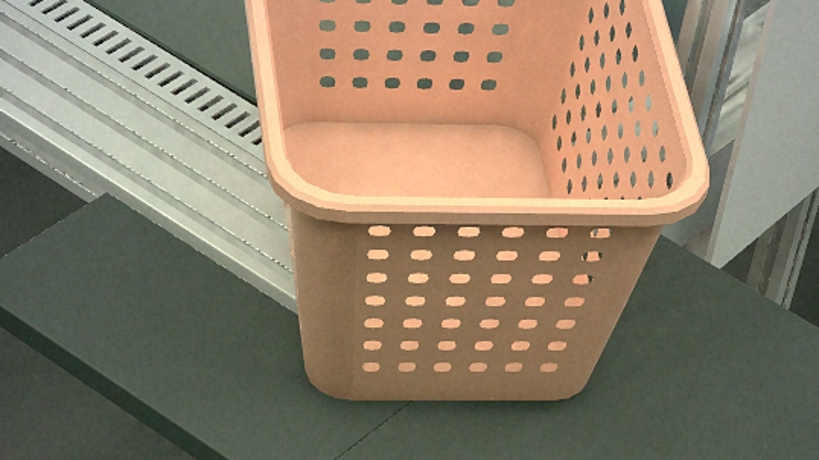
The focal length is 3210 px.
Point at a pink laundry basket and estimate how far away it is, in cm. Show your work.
Pixel: (484, 242)
Endpoints: (272, 187), (707, 187)
Apparent size = 707 - 272 = 435 px
Actual size ≈ 25.0 cm
Depth = focal length * actual size / apparent size = 3210 * 25.0 / 435 = 184.5 cm
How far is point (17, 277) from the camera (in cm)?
198.0
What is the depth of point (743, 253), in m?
3.337
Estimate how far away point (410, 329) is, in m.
1.894
